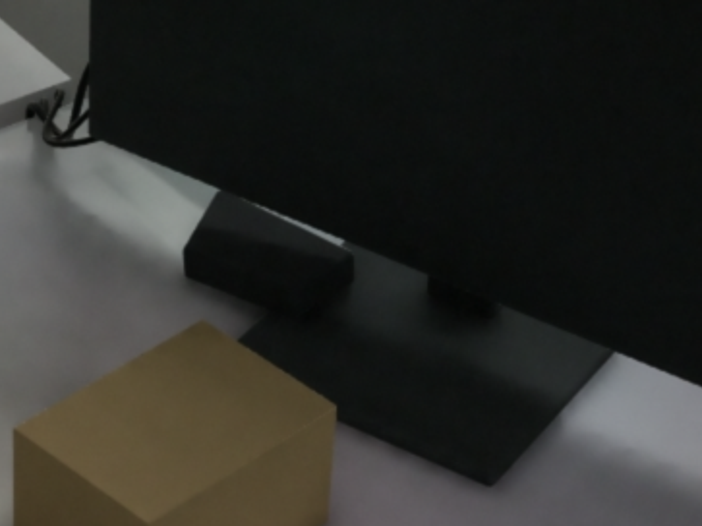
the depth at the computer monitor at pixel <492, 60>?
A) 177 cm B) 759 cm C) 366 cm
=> A) 177 cm
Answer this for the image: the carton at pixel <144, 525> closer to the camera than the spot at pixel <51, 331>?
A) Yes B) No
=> A) Yes
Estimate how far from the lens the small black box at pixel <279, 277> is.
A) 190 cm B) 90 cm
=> A) 190 cm
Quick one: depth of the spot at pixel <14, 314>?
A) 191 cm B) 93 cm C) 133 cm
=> A) 191 cm
